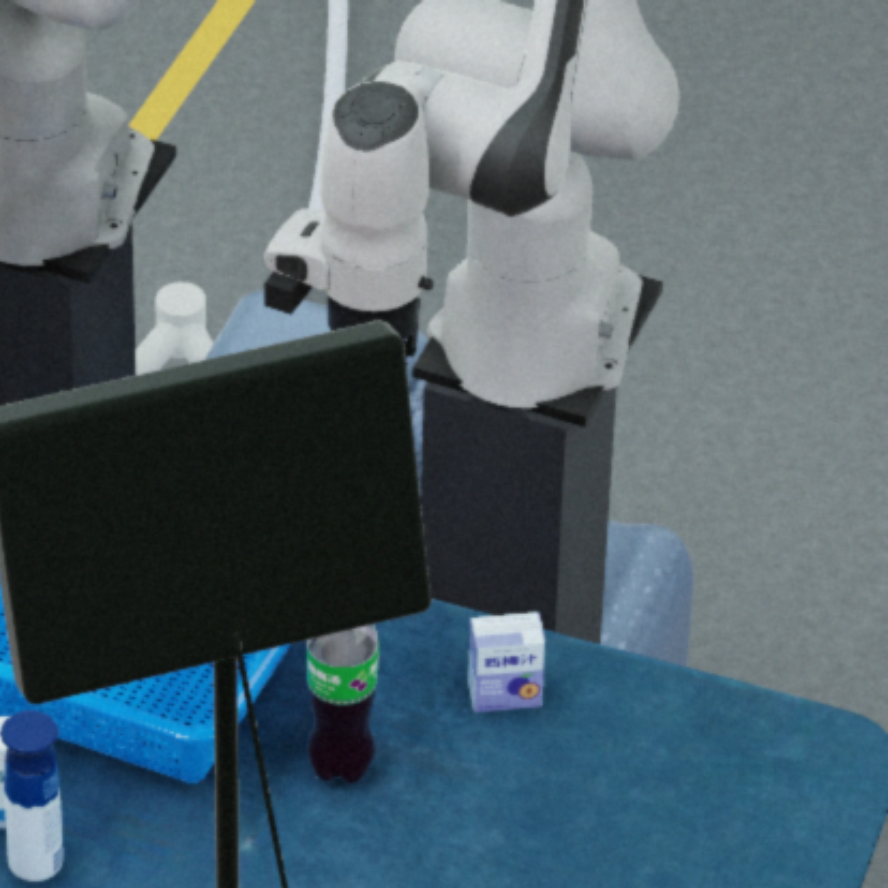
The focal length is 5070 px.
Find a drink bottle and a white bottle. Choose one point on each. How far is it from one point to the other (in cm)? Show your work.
Drink bottle: at (344, 736), depth ≈ 448.6 cm
White bottle: at (26, 816), depth ≈ 438.8 cm
Gap across the image ≈ 28.5 cm
Depth gap = 448.6 - 438.8 = 9.8 cm
Straight-line distance = sqrt(gap across the image^2 + depth gap^2) = sqrt(28.5^2 + 9.8^2) = 30.1 cm
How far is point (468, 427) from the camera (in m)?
4.676
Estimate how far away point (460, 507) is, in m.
4.750
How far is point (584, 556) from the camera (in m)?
4.834
